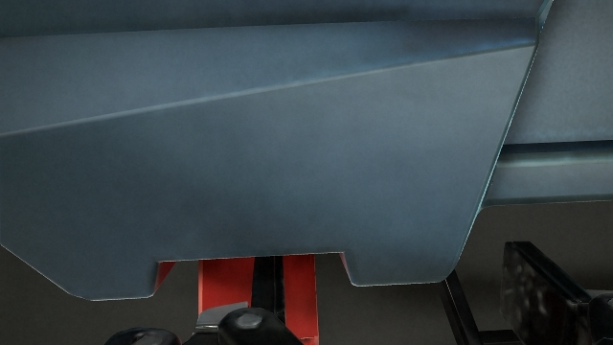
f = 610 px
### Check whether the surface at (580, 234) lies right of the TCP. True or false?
true

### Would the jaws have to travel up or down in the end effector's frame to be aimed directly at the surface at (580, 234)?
down

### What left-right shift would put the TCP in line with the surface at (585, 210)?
88 mm right

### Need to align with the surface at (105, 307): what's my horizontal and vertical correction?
97 mm left, then 40 mm down

